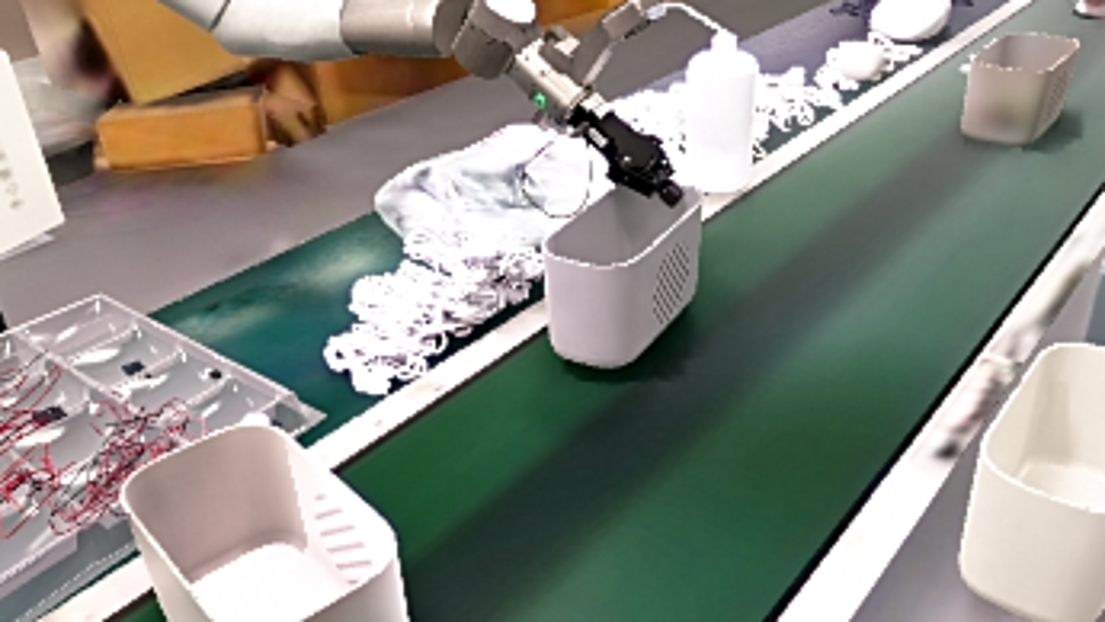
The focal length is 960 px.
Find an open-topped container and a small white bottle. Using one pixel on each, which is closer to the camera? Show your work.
Open-topped container: pixel (600, 312), depth ~ 89.2 cm
Small white bottle: pixel (715, 123), depth ~ 126.6 cm
Depths: 89.2 < 126.6
Closer to the camera: open-topped container
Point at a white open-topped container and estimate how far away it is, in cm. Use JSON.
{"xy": [209, 533], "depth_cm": 73.1}
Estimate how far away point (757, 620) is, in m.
0.687
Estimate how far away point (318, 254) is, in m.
1.199
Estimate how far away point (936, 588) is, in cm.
70.5
